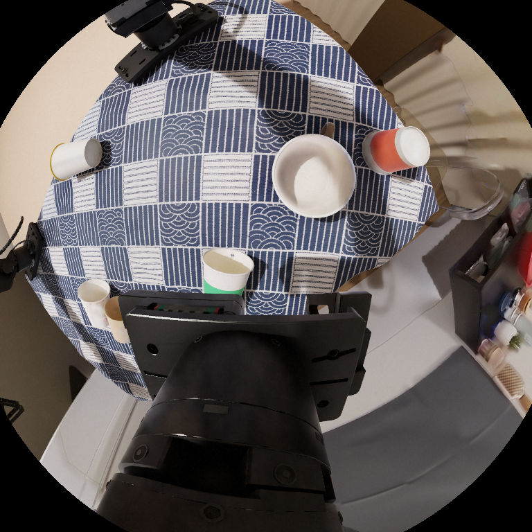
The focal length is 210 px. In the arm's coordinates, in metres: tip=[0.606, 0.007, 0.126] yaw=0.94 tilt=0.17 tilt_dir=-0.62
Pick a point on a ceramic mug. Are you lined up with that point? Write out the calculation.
Ceramic mug: at (307, 172)
Spot straight below the gripper: (259, 247)
Gap right in the image ≈ 0.073 m
Gap up in the image ≈ 0.117 m
Image right, in the arm's axes = (cos(yaw), sin(yaw)) = (cos(0.94), sin(0.94)) = (0.590, 0.808)
Image up, in the arm's axes = (-sin(yaw), cos(yaw)) = (-0.808, 0.590)
Move = gap right × image right + gap up × image up = 0.073 × (0.590, 0.808) + 0.117 × (-0.808, 0.590) = (-0.051, 0.128) m
Target = tip + move = (0.606, 0.007) + (-0.051, 0.128) = (0.555, 0.135) m
Length of the move = √((-0.051)² + 0.128²) = 0.138 m
Lined up (within 0.02 m)? 0.138 ≥ 0.02, so no
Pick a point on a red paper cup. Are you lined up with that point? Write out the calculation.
Red paper cup: at (411, 152)
Spot straight below the gripper: (259, 247)
Gap right in the image ≈ 0.195 m
Gap up in the image ≈ 0.156 m
Image right, in the arm's axes = (cos(yaw), sin(yaw)) = (cos(0.94), sin(0.94)) = (0.590, 0.808)
Image up, in the arm's axes = (-sin(yaw), cos(yaw)) = (-0.808, 0.590)
Move = gap right × image right + gap up × image up = 0.195 × (0.590, 0.808) + 0.156 × (-0.808, 0.590) = (-0.011, 0.250) m
Target = tip + move = (0.606, 0.007) + (-0.011, 0.250) = (0.595, 0.257) m
Length of the move = √((-0.011)² + 0.250²) = 0.250 m
Lined up (within 0.02 m)? 0.250 ≥ 0.02, so no
